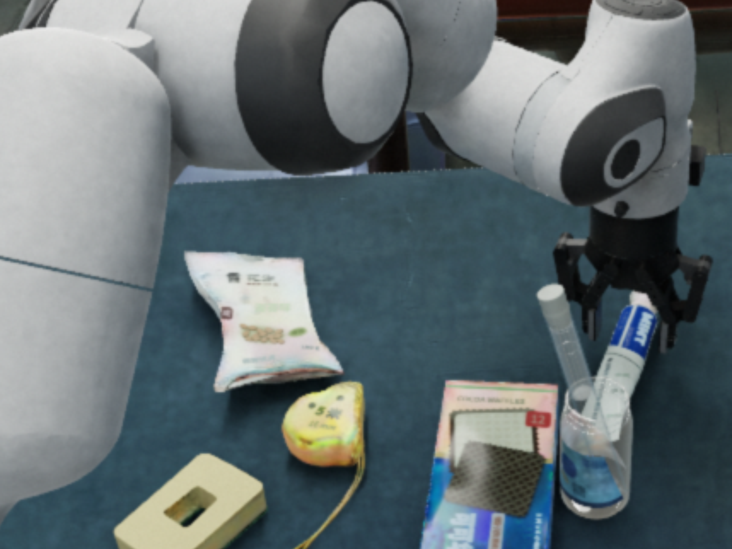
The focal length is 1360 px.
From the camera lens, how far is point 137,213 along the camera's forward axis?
0.607 metres

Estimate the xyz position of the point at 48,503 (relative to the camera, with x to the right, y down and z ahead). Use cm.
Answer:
(-27.0, 19.6, 117.9)

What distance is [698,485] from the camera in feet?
3.683

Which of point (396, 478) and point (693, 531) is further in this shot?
point (396, 478)

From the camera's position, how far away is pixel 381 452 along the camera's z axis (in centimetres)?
118.7

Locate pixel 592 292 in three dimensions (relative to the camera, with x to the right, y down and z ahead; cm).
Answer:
(20.0, 1.6, 119.1)

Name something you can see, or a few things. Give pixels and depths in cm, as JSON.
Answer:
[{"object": "white snack bag", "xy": [238, 292], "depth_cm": 130.6}, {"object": "clear cup", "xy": [599, 495], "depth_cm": 107.7}, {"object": "clear cylindrical container", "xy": [574, 362], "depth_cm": 102.8}, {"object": "yellow tape measure", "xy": [328, 416], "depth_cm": 117.1}]

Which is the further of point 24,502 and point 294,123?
point 24,502

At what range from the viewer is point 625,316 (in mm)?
1245

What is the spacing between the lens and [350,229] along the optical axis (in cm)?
144.1

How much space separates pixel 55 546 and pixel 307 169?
60.4 centimetres

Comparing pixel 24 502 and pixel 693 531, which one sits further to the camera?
pixel 24 502

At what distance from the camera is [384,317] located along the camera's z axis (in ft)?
4.348

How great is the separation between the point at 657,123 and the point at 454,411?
30.5cm

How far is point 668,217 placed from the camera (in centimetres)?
110.9

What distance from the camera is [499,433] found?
3.671 ft

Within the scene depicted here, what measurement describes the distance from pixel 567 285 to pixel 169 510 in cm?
39.4

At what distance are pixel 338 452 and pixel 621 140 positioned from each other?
0.371 metres
